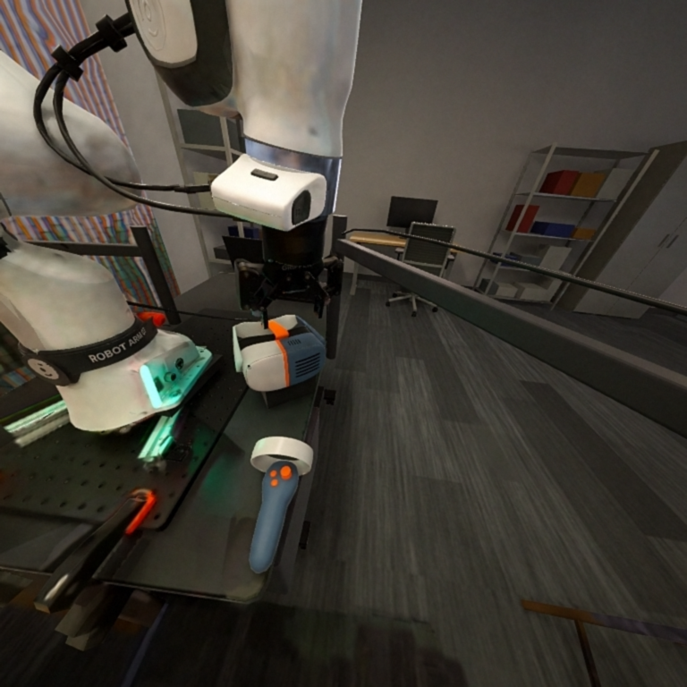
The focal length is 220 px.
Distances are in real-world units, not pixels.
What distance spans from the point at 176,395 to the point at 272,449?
0.24 meters

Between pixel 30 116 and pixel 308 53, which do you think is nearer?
pixel 308 53

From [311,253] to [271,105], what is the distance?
0.379ft

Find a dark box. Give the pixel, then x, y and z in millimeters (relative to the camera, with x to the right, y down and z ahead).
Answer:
[302, 388], at (-90, 100, 475)

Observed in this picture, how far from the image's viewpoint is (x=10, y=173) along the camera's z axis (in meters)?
0.20

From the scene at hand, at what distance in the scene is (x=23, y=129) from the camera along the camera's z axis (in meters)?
0.20

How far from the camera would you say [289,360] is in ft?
1.30

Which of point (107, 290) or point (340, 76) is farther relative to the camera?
point (107, 290)

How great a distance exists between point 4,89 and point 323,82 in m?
0.29

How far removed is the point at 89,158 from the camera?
0.23 metres

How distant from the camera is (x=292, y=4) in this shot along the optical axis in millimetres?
125

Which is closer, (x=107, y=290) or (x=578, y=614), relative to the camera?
(x=107, y=290)

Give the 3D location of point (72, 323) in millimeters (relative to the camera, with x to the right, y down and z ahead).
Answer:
(-330, -24, 262)

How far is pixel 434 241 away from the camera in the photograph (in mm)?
279

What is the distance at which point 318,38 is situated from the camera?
13.6 cm

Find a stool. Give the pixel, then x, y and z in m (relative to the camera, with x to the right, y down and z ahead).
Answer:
(674,635), at (0.743, 0.656, 0.484)

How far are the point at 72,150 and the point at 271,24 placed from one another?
221mm

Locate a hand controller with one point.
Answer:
(284,487)

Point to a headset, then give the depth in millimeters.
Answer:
(285, 350), 391 millimeters

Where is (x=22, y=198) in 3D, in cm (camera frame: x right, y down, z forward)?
(-31.6, -14.3, 21.2)

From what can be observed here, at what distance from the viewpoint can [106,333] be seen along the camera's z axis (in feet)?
0.95
